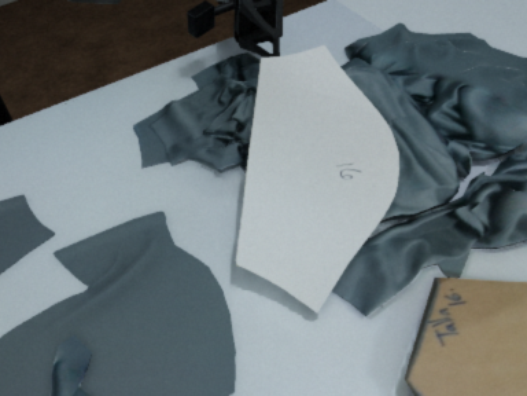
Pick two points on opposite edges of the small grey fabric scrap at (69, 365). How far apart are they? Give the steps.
Real span ~ 3.9 cm
Endpoints: (53, 365), (89, 365)
Span in pixels = 89 - 53 = 36 px
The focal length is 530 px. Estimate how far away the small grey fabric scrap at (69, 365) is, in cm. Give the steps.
Depth = focal length * real span / span in pixels = 530 * 3.9 / 36 = 57.4 cm
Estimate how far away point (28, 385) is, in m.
0.566
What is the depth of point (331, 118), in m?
0.710
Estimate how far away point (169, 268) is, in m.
0.645
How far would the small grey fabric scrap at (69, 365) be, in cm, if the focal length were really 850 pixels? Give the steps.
Depth = focal length * real span / span in pixels = 850 * 3.9 / 36 = 92.1 cm
